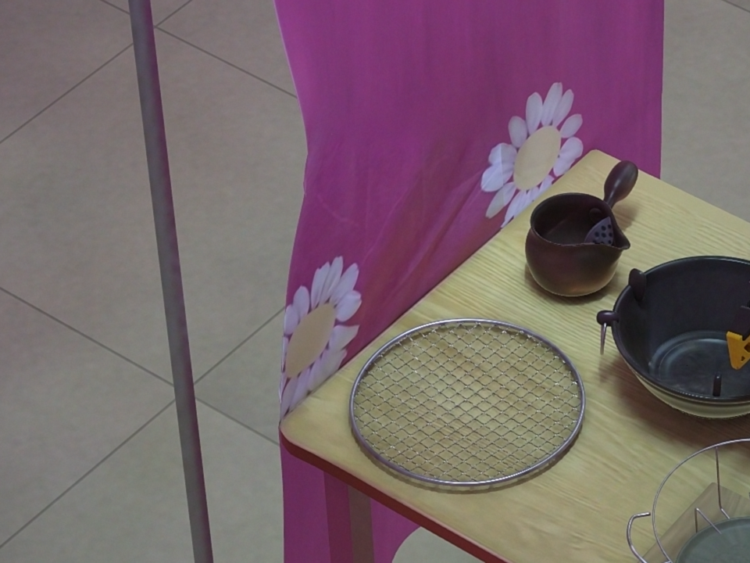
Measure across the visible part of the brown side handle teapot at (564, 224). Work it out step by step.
True span ≈ 10.7 cm
Opposite edges: (529, 220), (621, 231)
Span in the image = sqrt((621 - 529)^2 + (231 - 220)^2) = 93 px
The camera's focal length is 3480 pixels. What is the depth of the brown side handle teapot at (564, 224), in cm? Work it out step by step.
Depth = focal length * true span / span in the image = 3480 * 10.7 / 93 = 400.4 cm
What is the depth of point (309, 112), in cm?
362.6
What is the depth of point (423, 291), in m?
4.036
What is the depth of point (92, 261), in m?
5.200
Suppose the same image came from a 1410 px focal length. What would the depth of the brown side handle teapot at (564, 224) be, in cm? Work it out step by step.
Depth = focal length * true span / span in the image = 1410 * 10.7 / 93 = 162.2 cm
